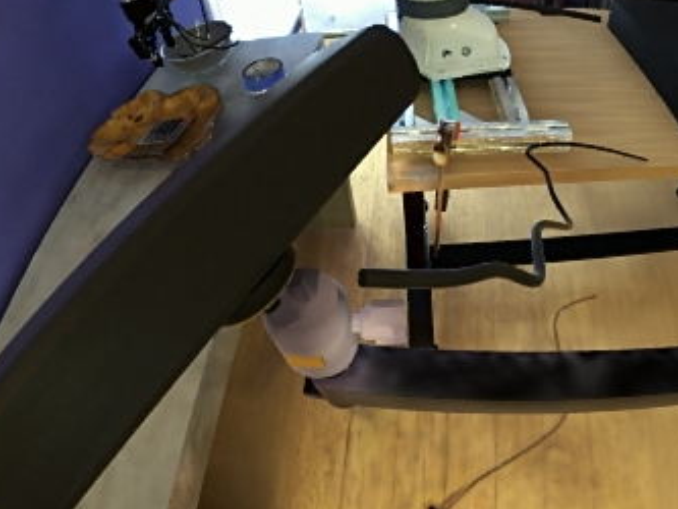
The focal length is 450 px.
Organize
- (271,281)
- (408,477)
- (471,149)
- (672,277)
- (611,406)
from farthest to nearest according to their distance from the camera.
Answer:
(672,277)
(408,477)
(471,149)
(611,406)
(271,281)

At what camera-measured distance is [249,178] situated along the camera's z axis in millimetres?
101

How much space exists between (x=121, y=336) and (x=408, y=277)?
7.1 cm

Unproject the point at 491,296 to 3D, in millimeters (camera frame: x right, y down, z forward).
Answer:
(485, 140, 1393)

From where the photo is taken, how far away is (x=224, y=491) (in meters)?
1.164

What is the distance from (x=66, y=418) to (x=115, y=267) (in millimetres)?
33

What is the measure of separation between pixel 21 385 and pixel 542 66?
3.160 feet

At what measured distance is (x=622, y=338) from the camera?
1.217 m

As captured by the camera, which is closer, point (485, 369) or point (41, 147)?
point (485, 369)

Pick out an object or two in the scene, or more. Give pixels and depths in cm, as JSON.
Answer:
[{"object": "calculator", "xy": [161, 135], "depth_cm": 82.6}]

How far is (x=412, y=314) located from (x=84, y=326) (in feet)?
4.043

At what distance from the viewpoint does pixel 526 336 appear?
1293 millimetres

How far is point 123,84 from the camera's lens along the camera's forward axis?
3.254ft

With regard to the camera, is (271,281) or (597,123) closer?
(271,281)

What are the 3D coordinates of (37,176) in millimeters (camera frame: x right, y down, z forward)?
(-601, -137, 755)

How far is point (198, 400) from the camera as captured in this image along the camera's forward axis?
56.2 centimetres

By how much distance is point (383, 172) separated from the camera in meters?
1.776

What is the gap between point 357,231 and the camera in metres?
1.627
